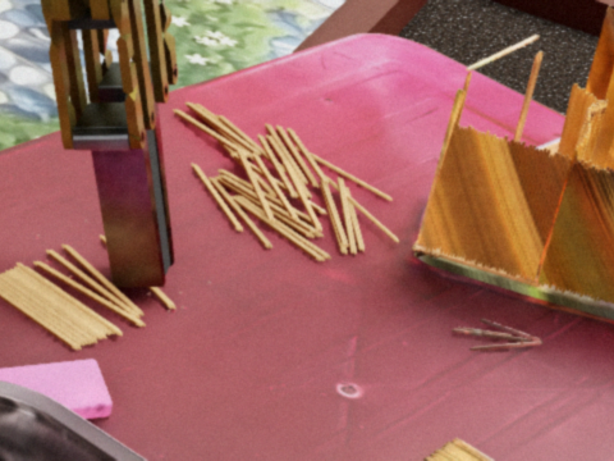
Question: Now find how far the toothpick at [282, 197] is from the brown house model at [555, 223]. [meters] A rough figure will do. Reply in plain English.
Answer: Close to 0.12 metres.

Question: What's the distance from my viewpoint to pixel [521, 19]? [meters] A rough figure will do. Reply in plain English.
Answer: About 2.07 metres.

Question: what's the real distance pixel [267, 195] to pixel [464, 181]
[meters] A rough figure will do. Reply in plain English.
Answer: Roughly 0.10 metres.

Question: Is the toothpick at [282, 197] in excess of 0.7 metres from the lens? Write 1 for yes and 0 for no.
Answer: 1

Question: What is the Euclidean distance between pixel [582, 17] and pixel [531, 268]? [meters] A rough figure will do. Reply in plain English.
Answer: About 1.07 metres, straight-line.

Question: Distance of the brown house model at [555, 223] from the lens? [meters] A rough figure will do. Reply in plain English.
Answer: It's 1.03 metres away.

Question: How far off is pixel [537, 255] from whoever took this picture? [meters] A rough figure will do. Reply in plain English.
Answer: Somewhere near 1.04 metres.

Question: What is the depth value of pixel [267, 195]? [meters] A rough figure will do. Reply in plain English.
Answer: The camera is 1.07 metres from pixel [267, 195].

